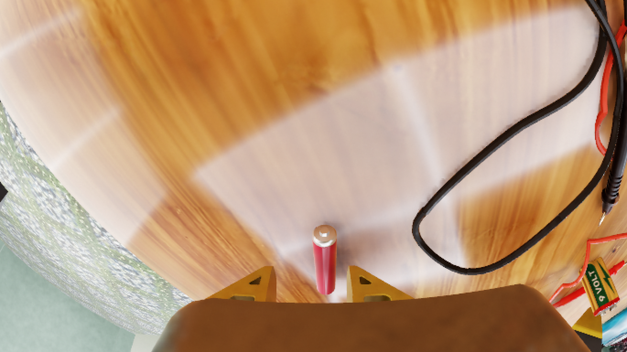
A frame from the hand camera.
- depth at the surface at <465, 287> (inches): 6
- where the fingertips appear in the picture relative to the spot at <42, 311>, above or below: above
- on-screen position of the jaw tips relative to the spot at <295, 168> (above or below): below
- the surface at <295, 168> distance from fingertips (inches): 2
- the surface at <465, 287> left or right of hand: right
